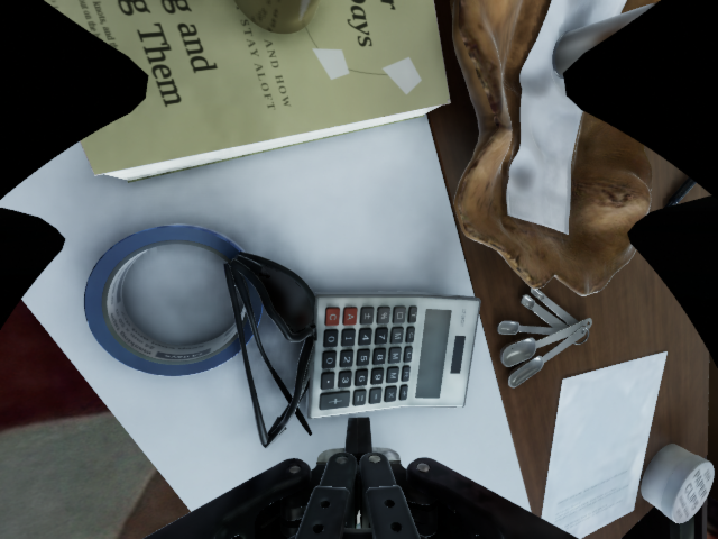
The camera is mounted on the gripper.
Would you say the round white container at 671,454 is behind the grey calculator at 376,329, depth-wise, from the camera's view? Yes
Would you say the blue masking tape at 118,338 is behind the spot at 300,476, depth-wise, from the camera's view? Yes
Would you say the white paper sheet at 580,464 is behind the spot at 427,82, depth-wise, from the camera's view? Yes
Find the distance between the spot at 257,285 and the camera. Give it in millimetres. 183 mm
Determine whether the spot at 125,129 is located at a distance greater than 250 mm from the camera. No
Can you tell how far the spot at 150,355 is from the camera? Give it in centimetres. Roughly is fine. 19 cm
